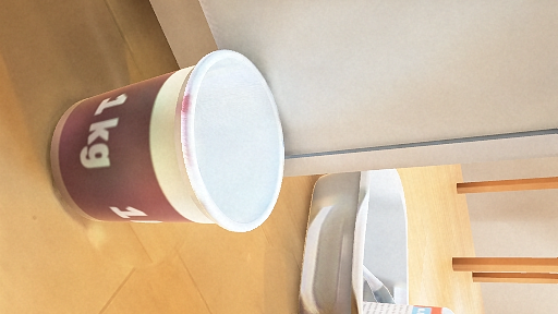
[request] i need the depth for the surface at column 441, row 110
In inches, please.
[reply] 13.5 in
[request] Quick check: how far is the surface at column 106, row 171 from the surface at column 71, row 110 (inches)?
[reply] 2.9 in
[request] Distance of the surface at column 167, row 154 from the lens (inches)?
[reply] 11.5 in
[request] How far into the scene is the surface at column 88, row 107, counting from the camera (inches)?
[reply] 13.7 in
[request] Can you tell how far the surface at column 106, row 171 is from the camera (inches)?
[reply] 12.6 in
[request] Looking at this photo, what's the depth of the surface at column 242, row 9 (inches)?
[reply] 13.8 in
